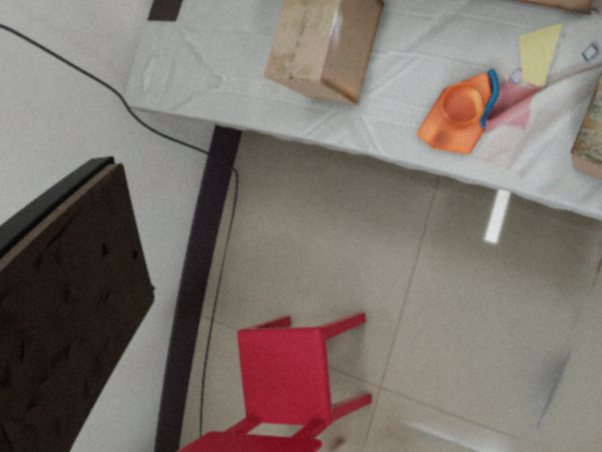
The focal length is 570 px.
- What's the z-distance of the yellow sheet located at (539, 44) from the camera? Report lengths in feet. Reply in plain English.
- 2.9 ft or so.
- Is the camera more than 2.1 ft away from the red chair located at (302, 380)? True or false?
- true
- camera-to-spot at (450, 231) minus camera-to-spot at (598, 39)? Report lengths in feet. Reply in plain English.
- 2.0 ft.
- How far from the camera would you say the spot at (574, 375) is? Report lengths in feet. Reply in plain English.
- Roughly 4.1 ft from the viewpoint.
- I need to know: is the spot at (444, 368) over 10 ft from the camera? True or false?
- false
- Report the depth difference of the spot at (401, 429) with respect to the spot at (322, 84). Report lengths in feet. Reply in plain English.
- Approximately 1.8 ft.
